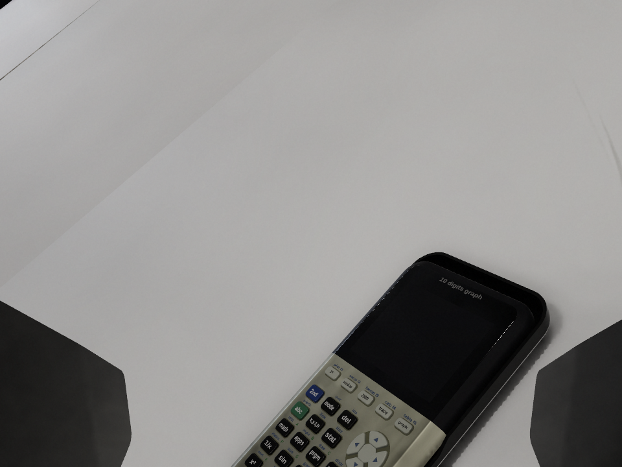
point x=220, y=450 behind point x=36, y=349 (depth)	31 centimetres.
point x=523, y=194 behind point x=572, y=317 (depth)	7 centimetres.
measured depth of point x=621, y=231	34 centimetres.
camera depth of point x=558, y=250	35 centimetres.
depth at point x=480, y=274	35 centimetres.
